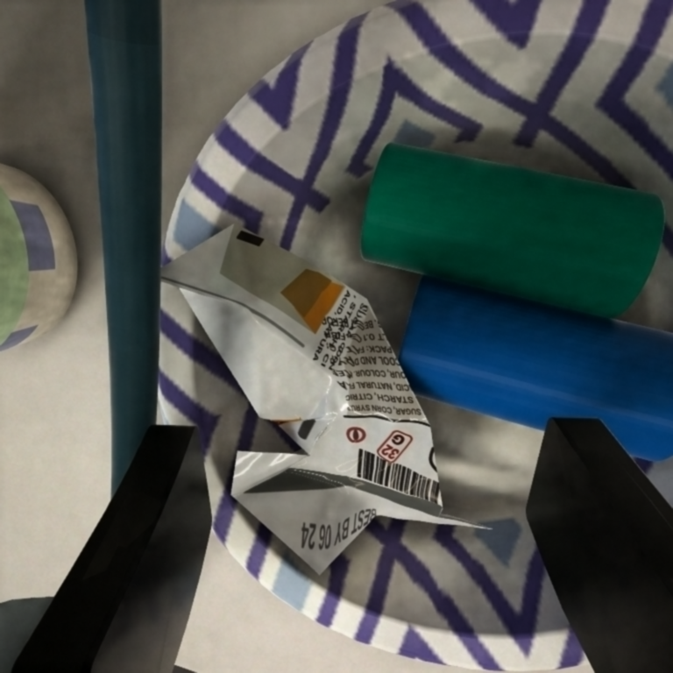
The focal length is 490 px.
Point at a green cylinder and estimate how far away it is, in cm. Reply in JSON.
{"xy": [556, 263], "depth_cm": 10.2}
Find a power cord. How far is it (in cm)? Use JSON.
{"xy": [135, 271], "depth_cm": 7.2}
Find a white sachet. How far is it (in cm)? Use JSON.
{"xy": [350, 406], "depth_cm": 11.2}
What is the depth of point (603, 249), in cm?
9.9
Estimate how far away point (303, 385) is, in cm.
11.3
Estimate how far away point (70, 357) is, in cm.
16.7
